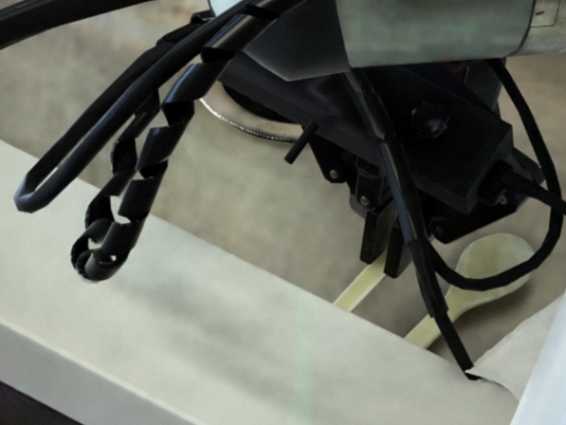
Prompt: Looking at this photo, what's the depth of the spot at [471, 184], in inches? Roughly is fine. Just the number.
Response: 39

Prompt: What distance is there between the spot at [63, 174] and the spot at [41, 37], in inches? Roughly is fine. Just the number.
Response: 19

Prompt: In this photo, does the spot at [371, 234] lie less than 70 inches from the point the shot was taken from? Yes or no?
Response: Yes.

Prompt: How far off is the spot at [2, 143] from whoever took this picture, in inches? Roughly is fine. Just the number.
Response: 42

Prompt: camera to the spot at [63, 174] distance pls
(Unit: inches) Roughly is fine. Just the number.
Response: 35

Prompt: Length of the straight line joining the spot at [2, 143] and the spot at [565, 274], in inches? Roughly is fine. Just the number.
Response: 13

